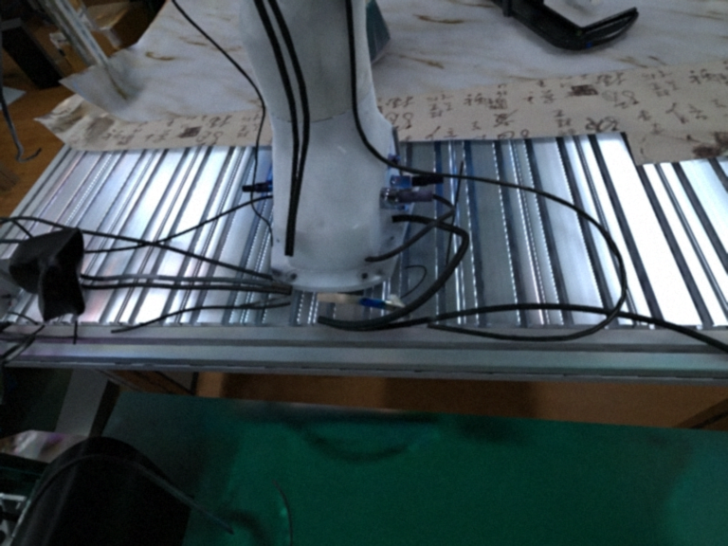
Prompt: What's the 3D distance the beige calligraphy cloth at (x=672, y=132) to the black chunky gadget at (x=31, y=264) in mm? Answer in a sentence.
Response: From the beige calligraphy cloth at (x=672, y=132) to the black chunky gadget at (x=31, y=264) it is 777 mm.

Prompt: What's the as-the-crow-flies distance from the surface at (x=573, y=178) to the surface at (x=391, y=49) in mm? Answer in a sentence.
Response: The vector from the surface at (x=573, y=178) to the surface at (x=391, y=49) has a length of 425 mm.

Prompt: the surface at (x=573, y=178) further than 700 mm from cam
True or false?
Response: False.

